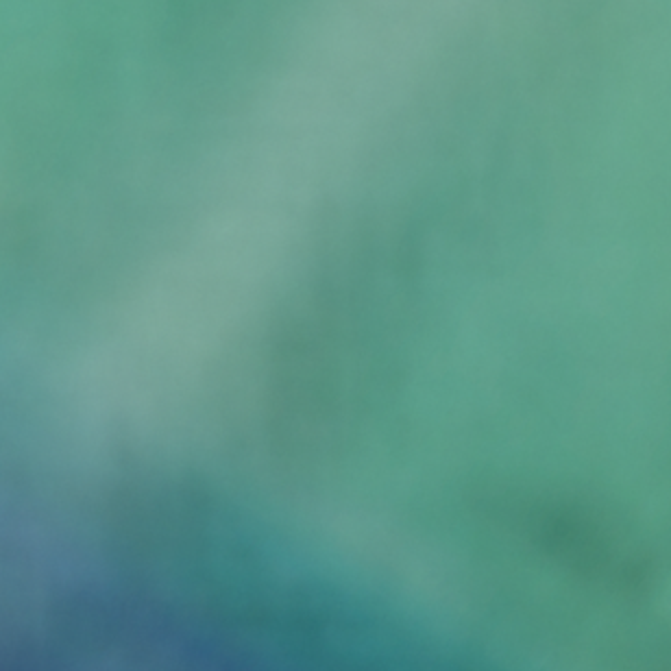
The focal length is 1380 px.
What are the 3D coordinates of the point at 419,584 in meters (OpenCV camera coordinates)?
(0.011, 0.031, 0.174)

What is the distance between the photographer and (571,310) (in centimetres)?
16.8

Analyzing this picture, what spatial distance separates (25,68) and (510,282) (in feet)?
0.207

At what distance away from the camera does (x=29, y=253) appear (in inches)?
6.56

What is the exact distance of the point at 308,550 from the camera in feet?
0.568

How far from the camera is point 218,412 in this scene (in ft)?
0.558

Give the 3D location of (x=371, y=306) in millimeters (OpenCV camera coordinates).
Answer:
(4, -4, 168)

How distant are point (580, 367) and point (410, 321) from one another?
2.2cm

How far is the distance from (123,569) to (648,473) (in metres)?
0.067

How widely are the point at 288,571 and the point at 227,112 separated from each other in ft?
0.189

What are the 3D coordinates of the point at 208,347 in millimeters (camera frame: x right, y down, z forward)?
(-16, 1, 169)

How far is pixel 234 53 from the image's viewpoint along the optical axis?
16.3cm

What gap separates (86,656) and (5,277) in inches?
1.94

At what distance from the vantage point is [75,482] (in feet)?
0.562

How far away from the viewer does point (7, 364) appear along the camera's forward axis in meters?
0.169

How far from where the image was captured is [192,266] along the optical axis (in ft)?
0.548

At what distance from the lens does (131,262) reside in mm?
167
